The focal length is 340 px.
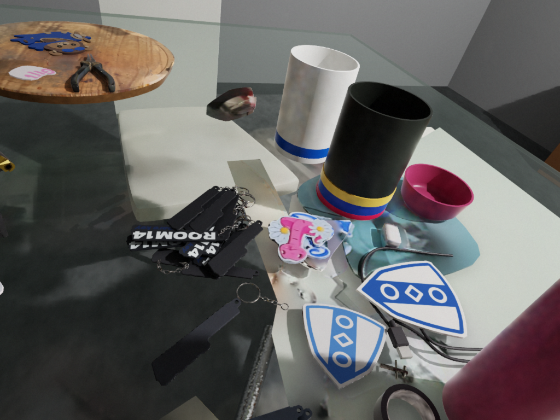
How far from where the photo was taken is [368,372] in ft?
1.020

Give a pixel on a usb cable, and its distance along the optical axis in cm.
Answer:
(403, 350), 32.9 cm

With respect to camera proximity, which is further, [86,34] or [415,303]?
[86,34]

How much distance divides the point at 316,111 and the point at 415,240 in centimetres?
22.7

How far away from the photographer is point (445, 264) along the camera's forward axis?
433 millimetres

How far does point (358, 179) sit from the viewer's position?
42.5 centimetres

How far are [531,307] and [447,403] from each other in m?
0.122

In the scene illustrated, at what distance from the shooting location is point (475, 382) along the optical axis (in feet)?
0.865

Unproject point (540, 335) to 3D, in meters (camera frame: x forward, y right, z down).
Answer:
(0.213, 0.161, 0.078)

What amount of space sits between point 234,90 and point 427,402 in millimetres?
594

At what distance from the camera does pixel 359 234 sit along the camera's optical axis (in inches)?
17.57

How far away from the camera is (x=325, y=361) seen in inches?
12.28

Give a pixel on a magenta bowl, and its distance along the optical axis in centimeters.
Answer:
(429, 200), 46.5 centimeters

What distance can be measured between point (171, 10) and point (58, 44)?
0.483 m

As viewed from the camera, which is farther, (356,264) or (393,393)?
(356,264)

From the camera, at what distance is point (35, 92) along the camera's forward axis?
0.535 meters

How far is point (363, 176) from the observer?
421 millimetres

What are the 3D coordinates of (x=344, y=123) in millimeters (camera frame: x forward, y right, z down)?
(409, 77, -103)

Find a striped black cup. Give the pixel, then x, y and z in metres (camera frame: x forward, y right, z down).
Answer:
(367,140), at (0.393, 0.100, -0.079)

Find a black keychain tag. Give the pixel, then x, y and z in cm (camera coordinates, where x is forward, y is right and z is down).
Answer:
(223, 260), at (36.0, -5.9, 5.2)

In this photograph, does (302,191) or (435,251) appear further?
(302,191)
